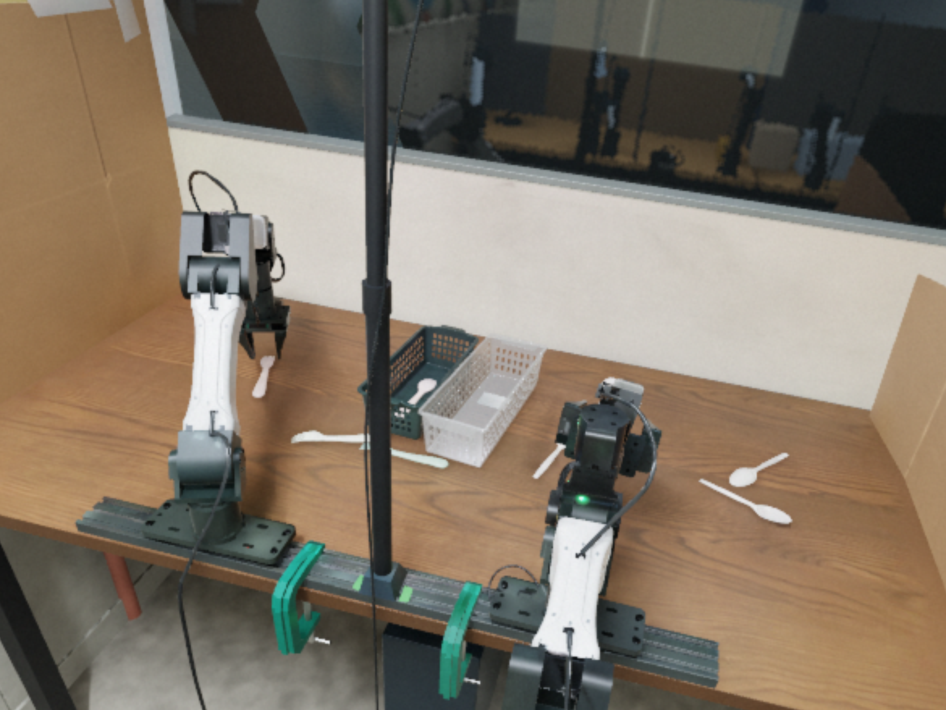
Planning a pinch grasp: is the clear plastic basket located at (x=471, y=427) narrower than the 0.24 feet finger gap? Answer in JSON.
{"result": false}
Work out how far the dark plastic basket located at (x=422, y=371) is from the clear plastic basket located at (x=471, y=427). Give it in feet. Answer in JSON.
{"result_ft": 1.1}
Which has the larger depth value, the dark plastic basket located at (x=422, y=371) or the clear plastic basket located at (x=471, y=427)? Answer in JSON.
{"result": "dark plastic basket"}
